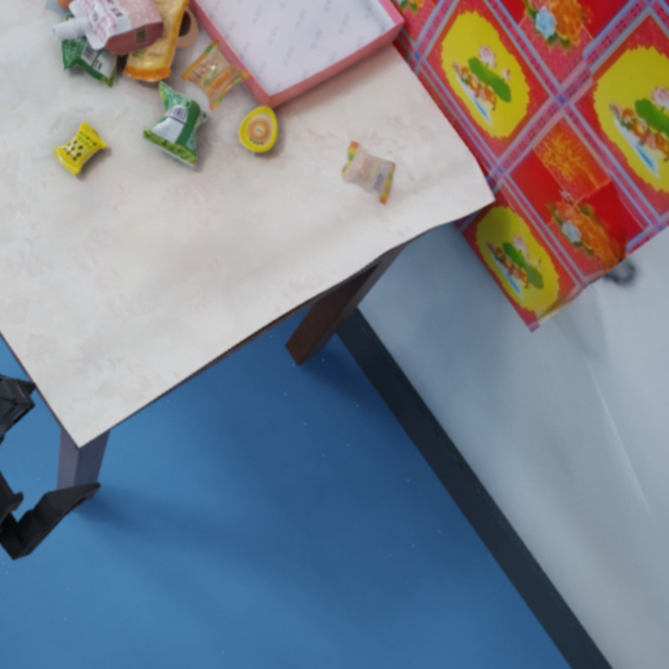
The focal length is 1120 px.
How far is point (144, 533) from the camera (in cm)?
161.9
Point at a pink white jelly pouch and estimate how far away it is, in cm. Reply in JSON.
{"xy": [124, 0], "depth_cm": 109.6}
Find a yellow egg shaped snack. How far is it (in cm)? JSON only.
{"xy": [256, 123], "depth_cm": 111.7}
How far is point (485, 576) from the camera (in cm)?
166.7
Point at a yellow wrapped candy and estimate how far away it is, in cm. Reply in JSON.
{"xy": [73, 148], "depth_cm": 108.4}
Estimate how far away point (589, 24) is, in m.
0.922
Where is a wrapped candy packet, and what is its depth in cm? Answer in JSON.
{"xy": [367, 175], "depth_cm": 111.4}
